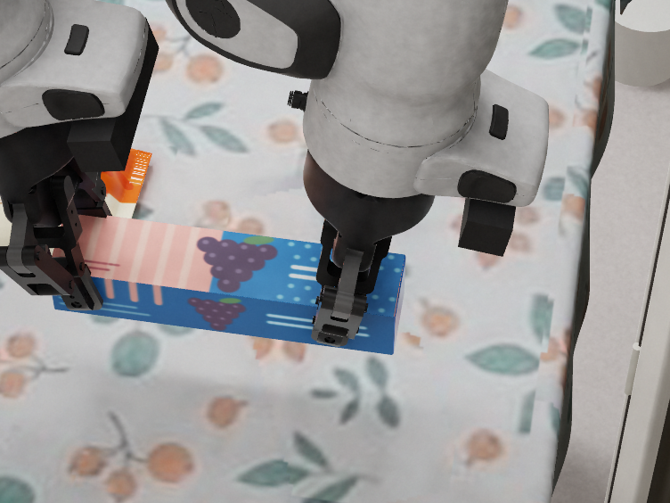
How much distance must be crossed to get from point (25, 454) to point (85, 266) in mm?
144

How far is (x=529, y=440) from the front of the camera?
1.40 metres

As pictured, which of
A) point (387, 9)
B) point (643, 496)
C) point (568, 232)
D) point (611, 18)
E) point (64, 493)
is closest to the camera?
point (387, 9)

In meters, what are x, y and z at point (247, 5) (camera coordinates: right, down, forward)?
(-0.043, -0.120, 1.095)

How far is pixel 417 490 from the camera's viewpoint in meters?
1.38

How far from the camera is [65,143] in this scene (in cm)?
124.0

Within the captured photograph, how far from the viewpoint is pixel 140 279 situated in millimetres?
1326

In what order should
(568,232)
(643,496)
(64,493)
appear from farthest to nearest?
1. (568,232)
2. (64,493)
3. (643,496)

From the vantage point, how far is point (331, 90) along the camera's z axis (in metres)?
1.15

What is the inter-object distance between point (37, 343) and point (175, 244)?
0.497ft

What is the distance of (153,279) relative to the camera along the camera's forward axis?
4.350 feet

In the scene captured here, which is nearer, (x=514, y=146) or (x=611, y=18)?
(x=514, y=146)

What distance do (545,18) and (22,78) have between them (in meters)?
0.53

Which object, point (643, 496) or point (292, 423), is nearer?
point (643, 496)

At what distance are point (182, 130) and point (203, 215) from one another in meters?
0.07

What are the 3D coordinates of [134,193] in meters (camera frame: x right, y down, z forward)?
(-0.134, -0.039, 1.502)

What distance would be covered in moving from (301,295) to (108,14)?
0.708 feet

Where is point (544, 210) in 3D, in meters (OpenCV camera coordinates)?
(0.141, -0.027, 1.502)

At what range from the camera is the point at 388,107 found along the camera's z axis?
1.13 m

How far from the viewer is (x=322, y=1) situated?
1088 millimetres

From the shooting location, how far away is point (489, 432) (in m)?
1.40

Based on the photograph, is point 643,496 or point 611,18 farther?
point 611,18

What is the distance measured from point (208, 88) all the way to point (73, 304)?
27.8 cm
